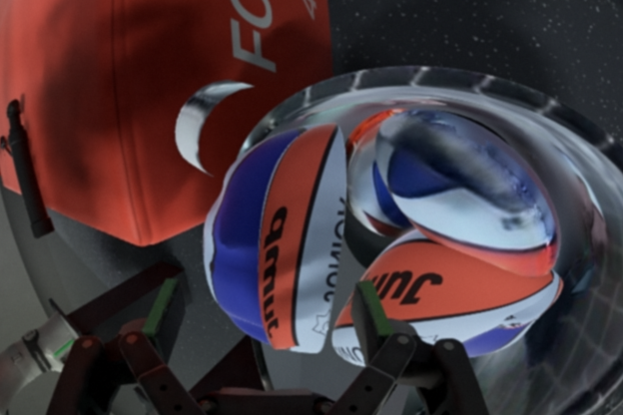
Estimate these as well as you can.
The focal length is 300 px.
forward gap from fingertips along the approach axis to the black hand pump at pixel (28, 172) ... 19.2 cm
L/R of the black hand pump at pixel (28, 172) w.r.t. gripper ... left
L/R of point (330, 340) w.r.t. gripper ... right
